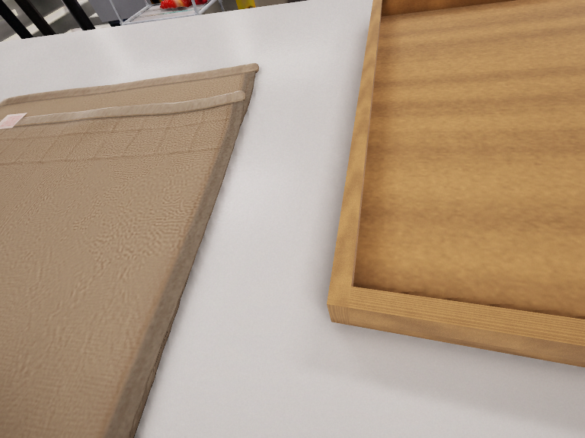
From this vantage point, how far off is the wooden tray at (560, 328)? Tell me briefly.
The wooden tray at (560, 328) sits 82 mm from the camera.
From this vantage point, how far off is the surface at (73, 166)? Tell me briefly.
The surface at (73, 166) sits 221 mm from the camera.
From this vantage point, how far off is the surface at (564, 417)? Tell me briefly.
The surface at (564, 417) sits 89 mm from the camera.
